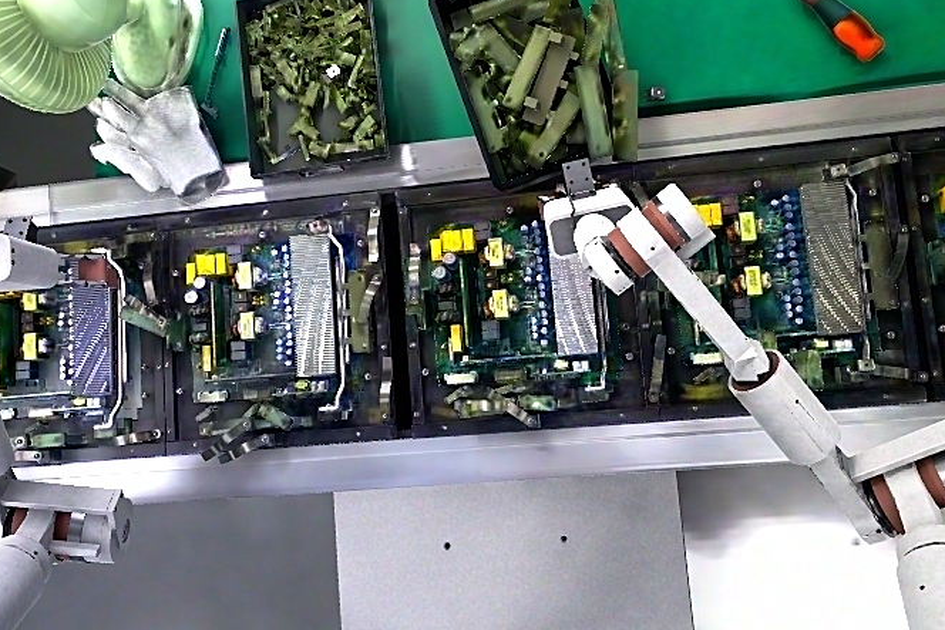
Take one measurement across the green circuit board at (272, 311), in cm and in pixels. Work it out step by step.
Actual size ≈ 20.3 cm
Edge pixels: (268, 242), (278, 396)
Size in pixels = √((278 - 268)² + (396 - 242)²) = 154 px
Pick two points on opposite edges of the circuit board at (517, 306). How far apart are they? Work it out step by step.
Actual size ≈ 22.3 cm
Edge pixels: (434, 313), (614, 298)
Size in pixels = √((614 - 434)² + (313 - 298)²) = 181 px
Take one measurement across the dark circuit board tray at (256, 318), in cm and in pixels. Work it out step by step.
Actual size ≈ 31.2 cm
Edge pixels: (244, 206), (271, 447)
Size in pixels = √((271 - 244)² + (447 - 206)²) = 243 px
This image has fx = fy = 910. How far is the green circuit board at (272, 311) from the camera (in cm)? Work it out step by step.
Distance = focal length · actual size / size in pixels = 910 · 20.3 / 154 = 120.0 cm
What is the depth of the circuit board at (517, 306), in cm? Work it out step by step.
Distance = focal length · actual size / size in pixels = 910 · 22.3 / 181 = 112.1 cm
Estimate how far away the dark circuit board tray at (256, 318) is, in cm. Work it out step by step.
Distance = focal length · actual size / size in pixels = 910 · 31.2 / 243 = 116.8 cm
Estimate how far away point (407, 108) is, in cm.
116.2
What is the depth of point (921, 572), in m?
0.719
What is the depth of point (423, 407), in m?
1.127
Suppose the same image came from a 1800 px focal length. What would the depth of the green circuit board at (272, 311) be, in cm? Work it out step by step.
Distance = focal length · actual size / size in pixels = 1800 · 20.3 / 154 = 237.3 cm
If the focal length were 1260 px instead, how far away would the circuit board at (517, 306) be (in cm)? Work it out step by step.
Distance = focal length · actual size / size in pixels = 1260 · 22.3 / 181 = 155.2 cm
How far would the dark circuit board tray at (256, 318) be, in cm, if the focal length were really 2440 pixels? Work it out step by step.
Distance = focal length · actual size / size in pixels = 2440 · 31.2 / 243 = 313.3 cm
